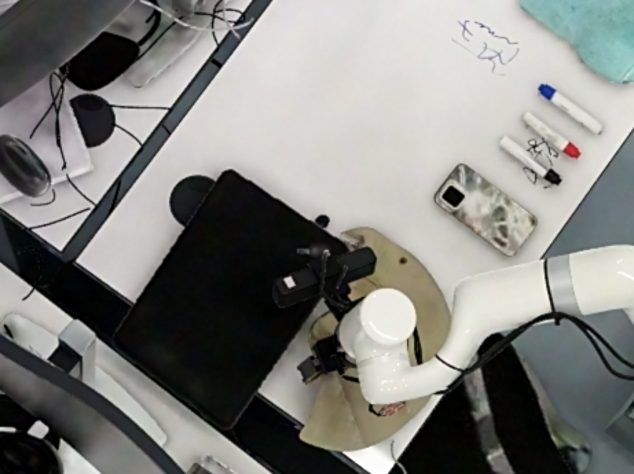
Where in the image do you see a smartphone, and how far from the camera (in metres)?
(510,231), 4.383 metres

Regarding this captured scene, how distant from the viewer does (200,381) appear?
4.271 metres

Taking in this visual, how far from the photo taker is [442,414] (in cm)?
493.3

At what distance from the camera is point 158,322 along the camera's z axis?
14.062ft

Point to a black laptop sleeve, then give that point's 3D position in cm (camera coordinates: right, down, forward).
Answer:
(186, 338), at (-20.5, 16.0, 428.1)

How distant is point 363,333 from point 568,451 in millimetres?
1255

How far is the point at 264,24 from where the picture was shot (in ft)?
14.601

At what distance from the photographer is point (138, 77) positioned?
4.402m

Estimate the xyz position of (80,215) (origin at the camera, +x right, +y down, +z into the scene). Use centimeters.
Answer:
(-38.0, -3.5, 436.4)

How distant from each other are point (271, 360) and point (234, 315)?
0.303 ft

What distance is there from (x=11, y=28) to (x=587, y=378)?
163.9cm

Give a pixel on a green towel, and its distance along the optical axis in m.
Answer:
[622, 15], 4.447 m

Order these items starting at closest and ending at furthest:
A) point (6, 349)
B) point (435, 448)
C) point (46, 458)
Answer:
point (6, 349) → point (46, 458) → point (435, 448)

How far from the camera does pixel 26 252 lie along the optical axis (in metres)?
4.980

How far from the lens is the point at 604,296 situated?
3.859 metres

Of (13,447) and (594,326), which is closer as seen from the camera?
(13,447)

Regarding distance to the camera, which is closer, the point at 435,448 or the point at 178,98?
the point at 178,98

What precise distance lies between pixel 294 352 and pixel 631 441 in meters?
0.879

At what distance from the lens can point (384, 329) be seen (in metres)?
3.903

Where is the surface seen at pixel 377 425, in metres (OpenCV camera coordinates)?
(0.096, 0.298, 4.314)

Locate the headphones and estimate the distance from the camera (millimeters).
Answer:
(26, 444), 4291 millimeters
